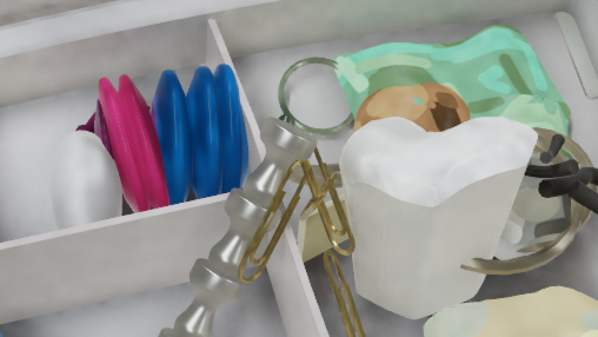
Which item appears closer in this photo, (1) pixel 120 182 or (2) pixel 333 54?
(1) pixel 120 182

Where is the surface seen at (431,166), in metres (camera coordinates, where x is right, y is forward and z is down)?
(0.025, 0.405, 0.000)

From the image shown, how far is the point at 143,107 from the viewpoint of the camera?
0.44m

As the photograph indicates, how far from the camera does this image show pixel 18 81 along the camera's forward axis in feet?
1.52

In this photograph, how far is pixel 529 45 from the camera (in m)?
0.48

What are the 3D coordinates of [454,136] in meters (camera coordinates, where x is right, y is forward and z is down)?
(0.030, 0.411, -0.006)

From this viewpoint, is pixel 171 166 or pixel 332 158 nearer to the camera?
pixel 171 166

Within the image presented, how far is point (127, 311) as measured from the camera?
449 mm

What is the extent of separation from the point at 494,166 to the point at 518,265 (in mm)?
38

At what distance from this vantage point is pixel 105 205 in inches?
17.03

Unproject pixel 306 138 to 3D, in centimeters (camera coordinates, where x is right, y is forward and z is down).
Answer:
(0.1, 41.4, -0.6)

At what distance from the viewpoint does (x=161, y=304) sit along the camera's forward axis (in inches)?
17.73

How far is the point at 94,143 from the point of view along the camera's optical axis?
0.44 metres

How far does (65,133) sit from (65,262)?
4.7cm

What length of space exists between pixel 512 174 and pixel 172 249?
2.94 inches

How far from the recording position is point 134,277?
444 millimetres

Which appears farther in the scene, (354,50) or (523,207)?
(354,50)

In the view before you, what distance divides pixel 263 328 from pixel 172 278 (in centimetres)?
2.1

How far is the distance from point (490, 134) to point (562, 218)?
3.9 centimetres

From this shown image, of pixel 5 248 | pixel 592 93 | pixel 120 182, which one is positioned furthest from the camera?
pixel 592 93

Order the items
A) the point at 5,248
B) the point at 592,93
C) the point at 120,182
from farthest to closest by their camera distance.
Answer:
1. the point at 592,93
2. the point at 120,182
3. the point at 5,248

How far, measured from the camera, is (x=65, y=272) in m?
0.43
